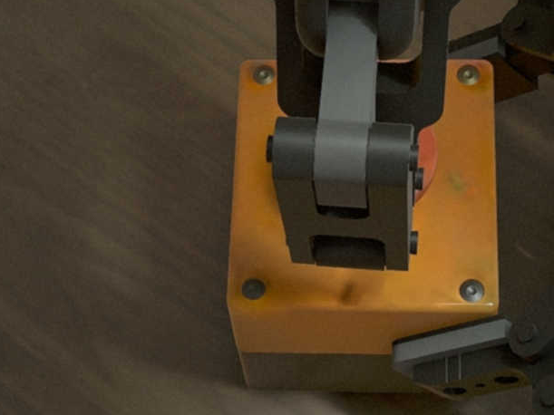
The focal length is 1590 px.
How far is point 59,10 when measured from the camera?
53.5cm

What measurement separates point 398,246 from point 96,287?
0.20 metres

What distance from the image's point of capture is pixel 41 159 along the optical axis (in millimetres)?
511

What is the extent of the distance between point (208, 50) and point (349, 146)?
251 millimetres

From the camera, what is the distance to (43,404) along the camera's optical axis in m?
0.47

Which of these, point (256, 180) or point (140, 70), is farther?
point (140, 70)

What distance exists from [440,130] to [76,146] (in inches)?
5.29

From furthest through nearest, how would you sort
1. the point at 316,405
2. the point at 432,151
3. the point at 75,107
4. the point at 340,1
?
the point at 75,107 → the point at 316,405 → the point at 432,151 → the point at 340,1

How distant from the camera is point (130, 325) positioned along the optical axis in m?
0.48

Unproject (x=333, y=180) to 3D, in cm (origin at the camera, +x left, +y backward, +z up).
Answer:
(-1.0, -28.2, 0.5)

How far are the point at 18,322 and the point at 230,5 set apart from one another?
0.422 ft

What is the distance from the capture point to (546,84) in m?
0.51

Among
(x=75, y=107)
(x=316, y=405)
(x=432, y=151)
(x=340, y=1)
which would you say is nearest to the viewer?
(x=340, y=1)

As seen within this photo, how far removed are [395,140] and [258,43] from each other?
0.25 m

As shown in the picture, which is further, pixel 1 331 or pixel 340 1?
pixel 1 331

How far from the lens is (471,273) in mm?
414

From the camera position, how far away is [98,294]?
48.8 centimetres

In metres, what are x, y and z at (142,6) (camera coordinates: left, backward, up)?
(0.045, -0.534, 0.067)

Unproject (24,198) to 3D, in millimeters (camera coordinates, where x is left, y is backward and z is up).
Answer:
(80, -505, 3)

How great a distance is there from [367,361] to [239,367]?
4.7 centimetres

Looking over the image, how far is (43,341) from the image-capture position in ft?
1.58

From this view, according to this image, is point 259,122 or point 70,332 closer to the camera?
point 259,122

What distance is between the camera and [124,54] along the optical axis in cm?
52.6
